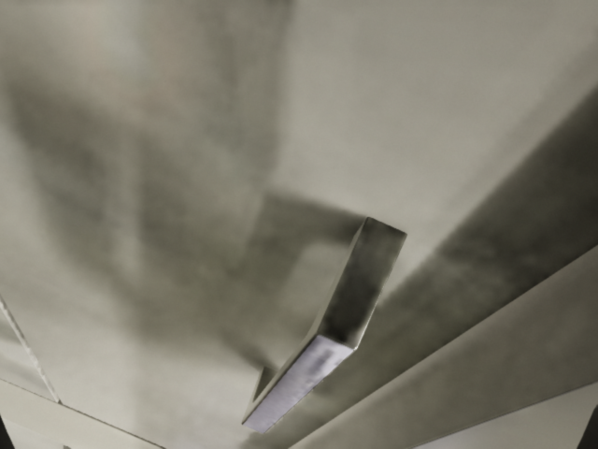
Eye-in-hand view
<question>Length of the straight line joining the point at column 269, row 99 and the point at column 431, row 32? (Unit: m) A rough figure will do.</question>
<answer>Approximately 0.04 m.</answer>
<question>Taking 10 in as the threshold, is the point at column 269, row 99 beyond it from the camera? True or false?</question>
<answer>false</answer>
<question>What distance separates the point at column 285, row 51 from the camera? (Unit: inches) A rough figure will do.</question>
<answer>The point at column 285, row 51 sits about 5 in away.</answer>
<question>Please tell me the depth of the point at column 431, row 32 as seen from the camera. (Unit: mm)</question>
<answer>Around 113 mm.</answer>
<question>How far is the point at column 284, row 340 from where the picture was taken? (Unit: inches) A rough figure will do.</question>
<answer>It's roughly 11 in from the lens.</answer>
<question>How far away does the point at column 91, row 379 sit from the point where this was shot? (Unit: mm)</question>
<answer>Somewhere near 503 mm.</answer>
